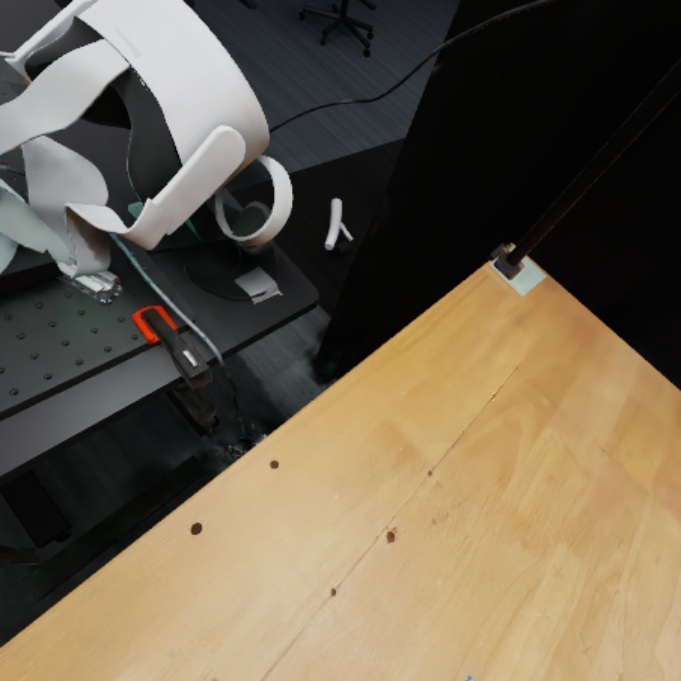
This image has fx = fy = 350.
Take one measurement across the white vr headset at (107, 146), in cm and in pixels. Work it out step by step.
Real size ≈ 20.6 cm
Edges: (61, 12), (141, 245)
Size in the image = √((141 − 61)² + (245 − 12)²) = 246 px
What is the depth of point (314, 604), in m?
0.29
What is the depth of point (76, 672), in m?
0.23
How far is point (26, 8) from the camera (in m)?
0.57
